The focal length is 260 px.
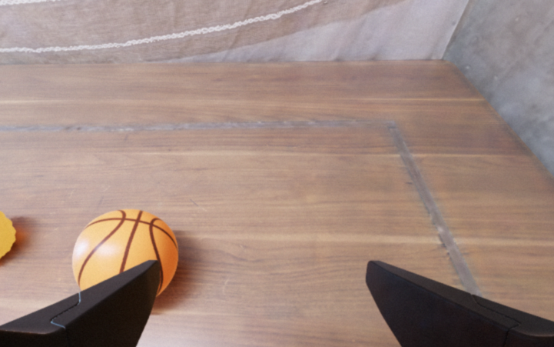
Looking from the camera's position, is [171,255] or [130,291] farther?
[171,255]

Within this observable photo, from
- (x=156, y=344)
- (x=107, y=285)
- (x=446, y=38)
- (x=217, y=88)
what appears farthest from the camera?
(x=446, y=38)

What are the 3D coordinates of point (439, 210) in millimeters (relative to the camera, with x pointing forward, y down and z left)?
(452, 63, -246)

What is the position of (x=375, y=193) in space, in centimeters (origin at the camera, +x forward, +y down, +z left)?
(46.2, 3.7, -15.4)

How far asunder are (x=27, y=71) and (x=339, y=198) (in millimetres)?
856

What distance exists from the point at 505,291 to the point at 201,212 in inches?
16.65

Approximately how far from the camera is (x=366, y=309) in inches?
13.18

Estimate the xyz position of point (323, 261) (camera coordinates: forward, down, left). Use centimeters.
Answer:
(37.0, 12.6, -5.9)

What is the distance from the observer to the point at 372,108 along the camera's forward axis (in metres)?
0.620

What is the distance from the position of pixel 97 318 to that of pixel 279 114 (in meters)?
0.551

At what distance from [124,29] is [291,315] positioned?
0.732 m

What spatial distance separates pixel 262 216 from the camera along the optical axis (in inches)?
16.02

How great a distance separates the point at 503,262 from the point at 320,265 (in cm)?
25.1

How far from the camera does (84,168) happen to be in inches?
16.91

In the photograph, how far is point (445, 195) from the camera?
47.5 centimetres

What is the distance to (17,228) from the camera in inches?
13.32

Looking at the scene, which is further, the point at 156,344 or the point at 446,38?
the point at 446,38

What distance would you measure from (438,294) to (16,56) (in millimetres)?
989

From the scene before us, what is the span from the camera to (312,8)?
2.199 ft

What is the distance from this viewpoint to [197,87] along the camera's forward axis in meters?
0.626

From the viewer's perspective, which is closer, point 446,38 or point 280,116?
point 280,116

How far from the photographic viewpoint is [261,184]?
0.450 metres

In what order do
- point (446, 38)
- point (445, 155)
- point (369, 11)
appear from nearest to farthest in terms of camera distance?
point (445, 155)
point (369, 11)
point (446, 38)
